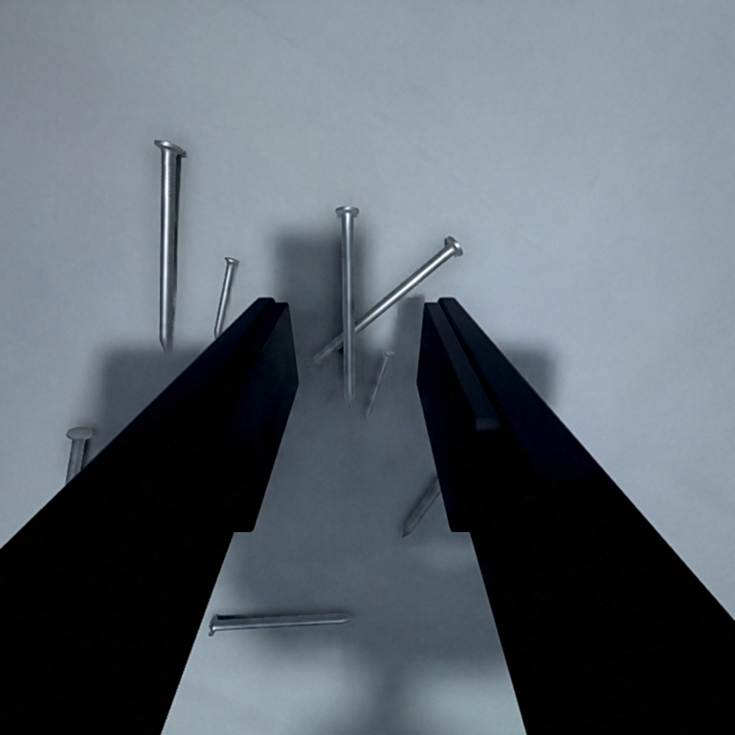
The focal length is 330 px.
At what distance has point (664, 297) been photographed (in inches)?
3.94

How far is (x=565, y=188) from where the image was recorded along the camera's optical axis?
92mm

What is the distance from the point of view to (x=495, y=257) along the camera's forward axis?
97 millimetres

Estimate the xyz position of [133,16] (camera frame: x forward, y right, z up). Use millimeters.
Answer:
(81, -59, 88)

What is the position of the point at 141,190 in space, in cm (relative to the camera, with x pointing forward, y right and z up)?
(9.2, -6.4, 5.0)

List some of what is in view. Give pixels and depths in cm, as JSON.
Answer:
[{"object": "short grey nail", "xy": [225, 291], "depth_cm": 9.7}, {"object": "long grey nail", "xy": [350, 329], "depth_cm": 9.6}]

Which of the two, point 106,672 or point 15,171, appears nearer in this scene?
point 106,672

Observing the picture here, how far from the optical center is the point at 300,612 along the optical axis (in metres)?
0.135

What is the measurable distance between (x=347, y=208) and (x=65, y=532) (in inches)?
3.35

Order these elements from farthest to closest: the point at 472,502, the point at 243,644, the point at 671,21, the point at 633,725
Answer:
the point at 243,644
the point at 671,21
the point at 472,502
the point at 633,725

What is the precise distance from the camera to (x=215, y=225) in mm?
95

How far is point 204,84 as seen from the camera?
0.280 feet

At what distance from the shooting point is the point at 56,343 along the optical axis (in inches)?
4.09

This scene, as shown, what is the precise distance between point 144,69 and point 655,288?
156 mm

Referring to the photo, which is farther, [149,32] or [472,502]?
[149,32]

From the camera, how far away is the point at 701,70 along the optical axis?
84mm

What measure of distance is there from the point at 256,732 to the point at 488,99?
0.268 metres

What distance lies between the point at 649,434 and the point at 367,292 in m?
0.109
